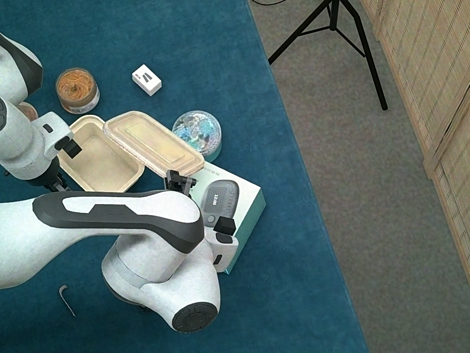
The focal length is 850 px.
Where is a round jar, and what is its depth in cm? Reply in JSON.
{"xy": [92, 96], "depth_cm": 178.8}
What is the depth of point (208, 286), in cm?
124.3
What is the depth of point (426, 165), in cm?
249.5
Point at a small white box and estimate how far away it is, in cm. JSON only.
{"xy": [145, 79], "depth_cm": 181.2}
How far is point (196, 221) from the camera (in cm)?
119.3
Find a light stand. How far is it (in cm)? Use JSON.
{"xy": [376, 79], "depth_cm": 252.5}
